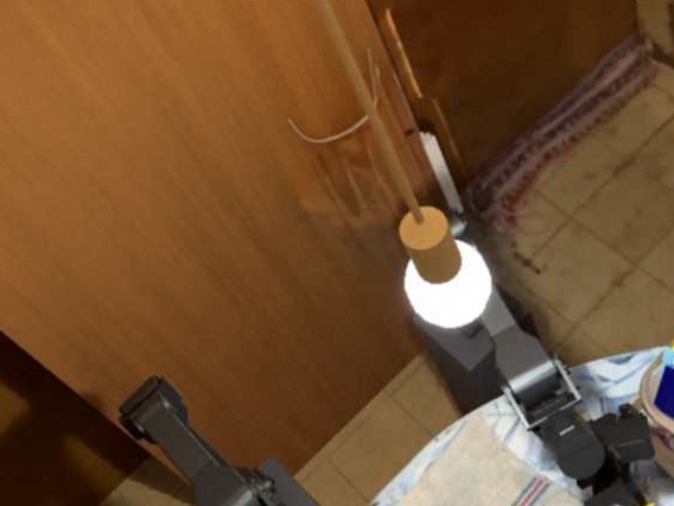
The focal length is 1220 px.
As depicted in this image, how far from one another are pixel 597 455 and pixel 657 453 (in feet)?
1.24

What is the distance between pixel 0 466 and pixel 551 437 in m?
1.49

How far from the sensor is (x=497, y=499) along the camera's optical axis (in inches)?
72.31

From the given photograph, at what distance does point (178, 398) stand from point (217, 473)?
173mm

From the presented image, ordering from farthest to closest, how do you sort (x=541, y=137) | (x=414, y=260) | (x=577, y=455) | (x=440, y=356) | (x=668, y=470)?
(x=541, y=137) → (x=440, y=356) → (x=668, y=470) → (x=577, y=455) → (x=414, y=260)

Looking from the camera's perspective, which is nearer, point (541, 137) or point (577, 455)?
point (577, 455)

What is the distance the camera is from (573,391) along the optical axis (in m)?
1.46

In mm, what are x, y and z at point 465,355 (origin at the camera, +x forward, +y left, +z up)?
(1966, -208, -166)

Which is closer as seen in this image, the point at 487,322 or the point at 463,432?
the point at 487,322

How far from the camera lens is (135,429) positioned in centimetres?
160.2

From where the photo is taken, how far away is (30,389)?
2476 mm

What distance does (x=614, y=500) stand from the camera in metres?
1.46

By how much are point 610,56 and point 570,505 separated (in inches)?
60.88

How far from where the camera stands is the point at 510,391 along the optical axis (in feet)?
4.83

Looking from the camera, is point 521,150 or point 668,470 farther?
point 521,150

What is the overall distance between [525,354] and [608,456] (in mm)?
164

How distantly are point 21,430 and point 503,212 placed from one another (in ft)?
4.02

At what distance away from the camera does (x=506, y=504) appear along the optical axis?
1830 millimetres

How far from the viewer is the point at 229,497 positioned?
145.2 centimetres

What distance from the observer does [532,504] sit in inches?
71.61

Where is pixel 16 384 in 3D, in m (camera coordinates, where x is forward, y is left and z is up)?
(2.438, 0.641, -0.262)

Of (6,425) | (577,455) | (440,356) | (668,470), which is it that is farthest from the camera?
(6,425)

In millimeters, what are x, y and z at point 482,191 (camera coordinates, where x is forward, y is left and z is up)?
(2965, -355, 149)
